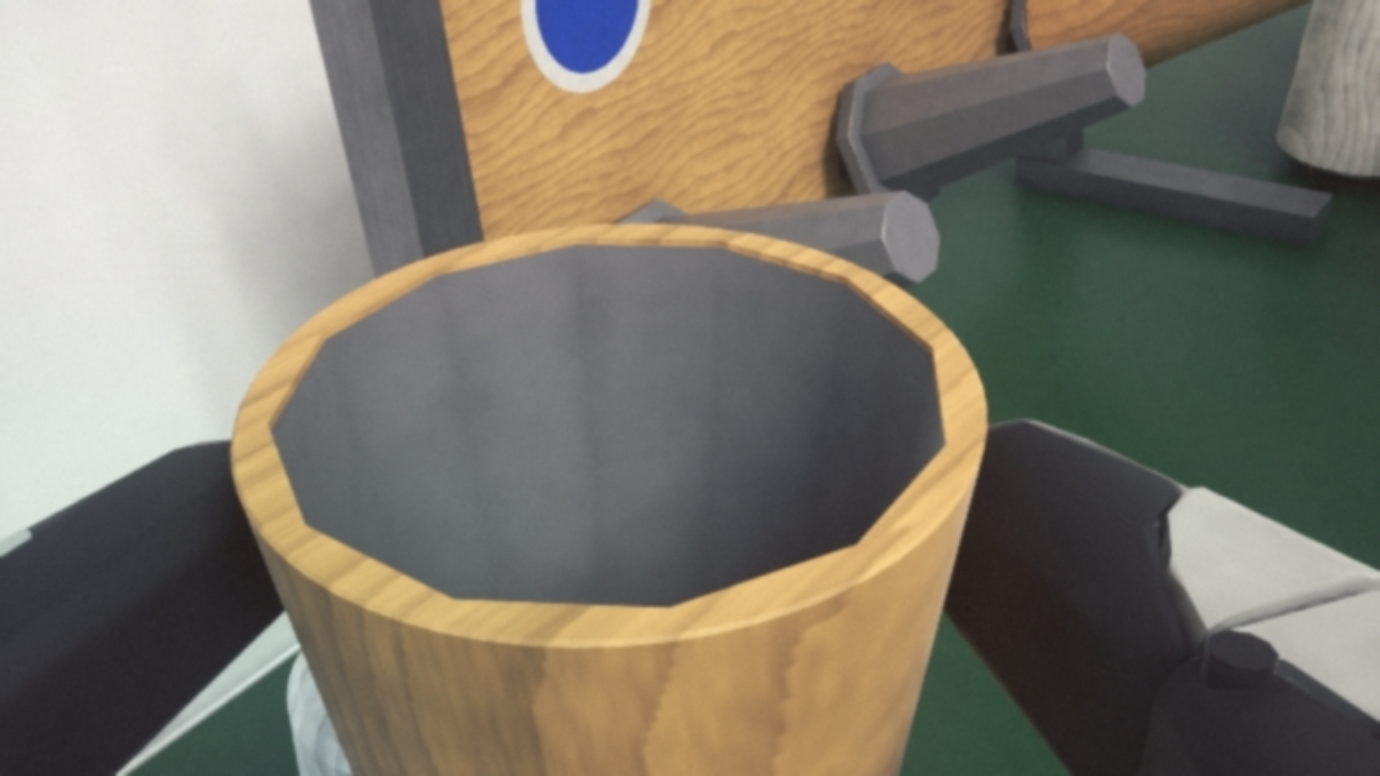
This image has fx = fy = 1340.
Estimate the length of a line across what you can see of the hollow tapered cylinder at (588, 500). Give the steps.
True span ≈ 4.5 cm
Endpoints: (240, 500), (969, 500)
Apparent span = 969 - 240 = 729 px
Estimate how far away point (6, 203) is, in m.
0.384
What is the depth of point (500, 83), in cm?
33.0
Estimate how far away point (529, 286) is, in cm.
11.4
